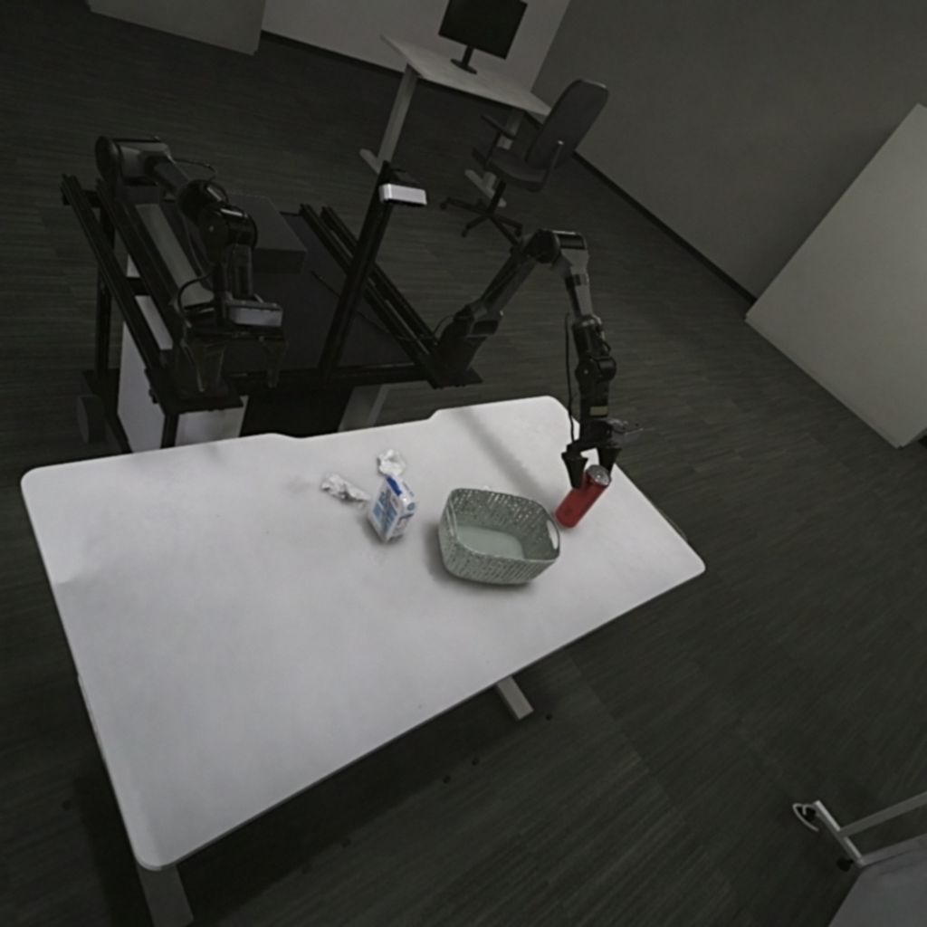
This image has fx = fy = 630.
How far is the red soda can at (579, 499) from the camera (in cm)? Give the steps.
Actual span ≈ 15.4 cm
Opposite edges: (560, 525), (604, 468)
Span in the image = √((604 − 560)² + (525 − 468)²) = 72 px
Depth = focal length × actual span / span in the image = 630 × 15.4 / 72 = 134.8 cm
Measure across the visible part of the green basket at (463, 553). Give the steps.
Actual span ≈ 17.3 cm
Opposite edges: (493, 582), (506, 493)
Span in the image = √((506 − 493)² + (582 − 493)²) = 90 px
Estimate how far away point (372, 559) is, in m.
1.08
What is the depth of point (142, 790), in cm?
71.7
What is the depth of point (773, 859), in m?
1.85
